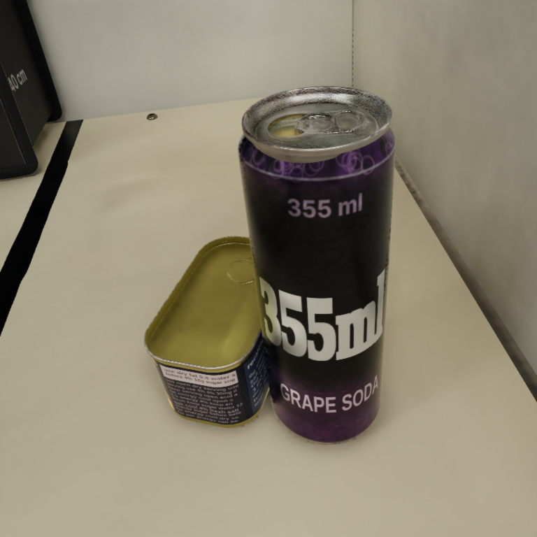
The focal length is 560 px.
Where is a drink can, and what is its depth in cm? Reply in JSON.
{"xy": [317, 249], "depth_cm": 19.5}
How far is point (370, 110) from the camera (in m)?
0.205
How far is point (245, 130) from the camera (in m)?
0.189
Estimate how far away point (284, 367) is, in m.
0.244
